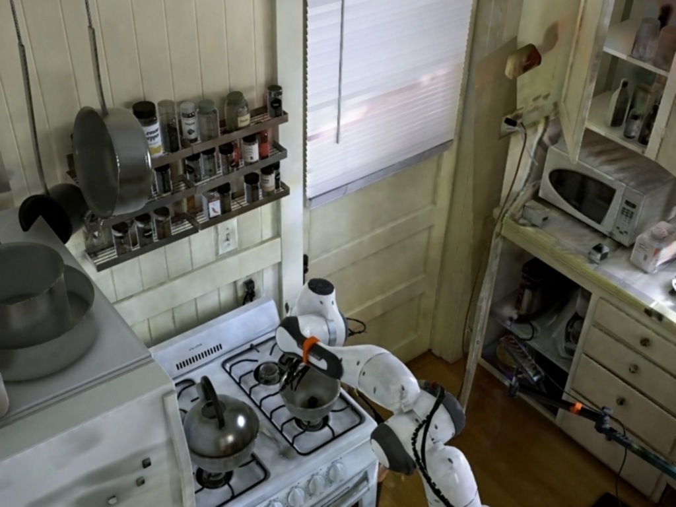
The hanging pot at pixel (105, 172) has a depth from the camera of 1.8 m.
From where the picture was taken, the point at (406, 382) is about 1.7 m away.
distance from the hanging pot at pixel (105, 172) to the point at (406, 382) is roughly 0.8 m
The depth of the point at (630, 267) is 3.0 m.
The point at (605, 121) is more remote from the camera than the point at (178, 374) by 0.7 m.
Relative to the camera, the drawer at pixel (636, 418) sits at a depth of 3.1 m.
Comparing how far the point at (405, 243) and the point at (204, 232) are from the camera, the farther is the point at (405, 243).
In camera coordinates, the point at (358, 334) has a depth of 3.4 m.
